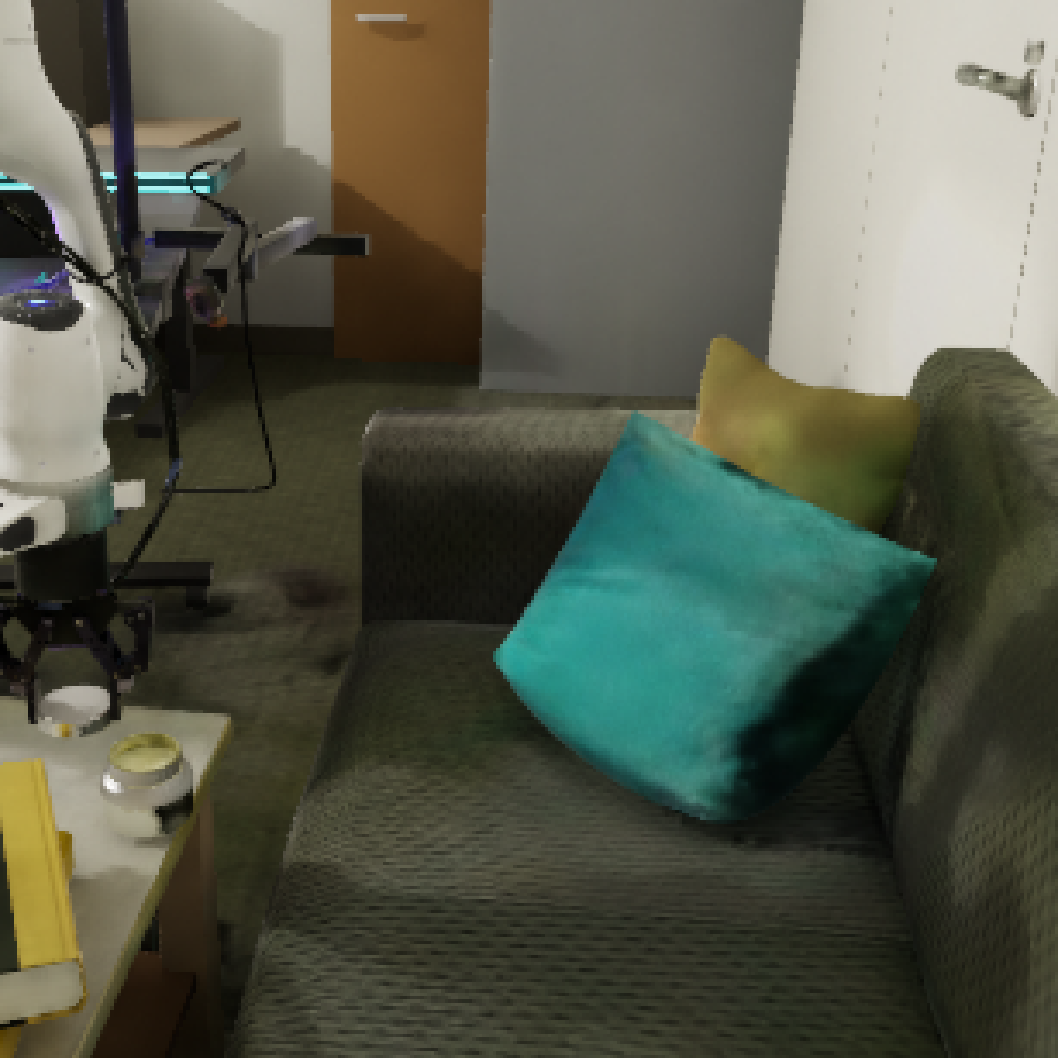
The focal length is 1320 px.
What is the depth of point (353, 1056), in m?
0.937
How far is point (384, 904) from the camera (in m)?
1.056
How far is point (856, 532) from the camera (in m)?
1.143
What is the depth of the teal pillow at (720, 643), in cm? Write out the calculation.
Actual size ≈ 29.1 cm
Edges: (554, 560), (857, 712)
Size in the image = √((857 - 554)² + (712 - 560)²) = 339 px
Distance = focal length · actual size / size in the image = 1320 · 29.1 / 339 = 113.3 cm
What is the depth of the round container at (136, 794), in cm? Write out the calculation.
Actual size ≈ 8.9 cm
Edges: (146, 734), (146, 836)
Size in the image = 836 - 734 = 102 px
Distance = focal length · actual size / size in the image = 1320 · 8.9 / 102 = 115.2 cm
